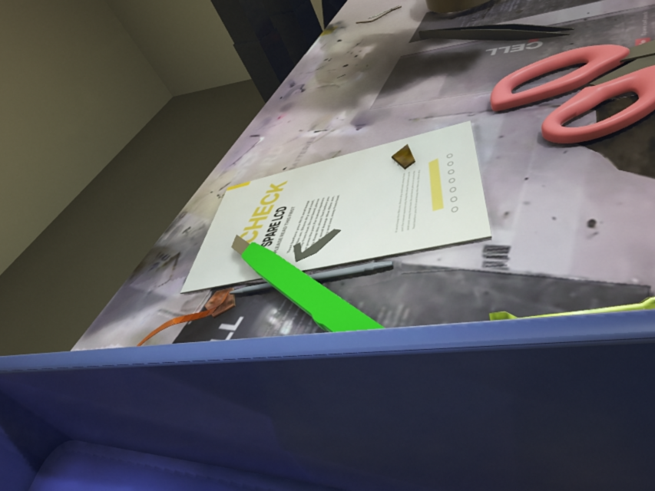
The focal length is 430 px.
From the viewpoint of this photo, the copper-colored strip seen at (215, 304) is 265 mm away.
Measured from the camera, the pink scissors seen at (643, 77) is 240 mm away.
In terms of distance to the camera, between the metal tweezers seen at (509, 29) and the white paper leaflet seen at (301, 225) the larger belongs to the metal tweezers.
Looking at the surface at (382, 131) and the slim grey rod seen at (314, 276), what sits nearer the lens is the slim grey rod seen at (314, 276).
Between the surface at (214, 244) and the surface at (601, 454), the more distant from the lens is the surface at (214, 244).
